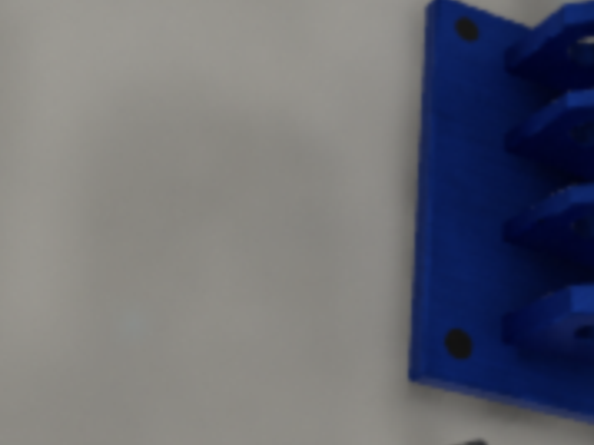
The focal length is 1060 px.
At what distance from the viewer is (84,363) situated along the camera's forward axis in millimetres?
234

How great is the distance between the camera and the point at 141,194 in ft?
0.837

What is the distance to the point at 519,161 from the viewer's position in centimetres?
29.5

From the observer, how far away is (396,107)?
297 millimetres

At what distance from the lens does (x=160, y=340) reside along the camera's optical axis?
0.244m

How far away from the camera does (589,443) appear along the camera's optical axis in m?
0.281

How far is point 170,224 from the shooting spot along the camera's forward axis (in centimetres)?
25.5

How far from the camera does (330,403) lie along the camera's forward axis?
0.837 ft

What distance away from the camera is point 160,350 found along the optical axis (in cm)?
24.3

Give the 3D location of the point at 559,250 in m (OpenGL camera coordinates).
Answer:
(0.070, -0.007, -0.283)

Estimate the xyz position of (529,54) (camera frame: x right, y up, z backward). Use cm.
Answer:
(6.5, 4.7, -29.6)
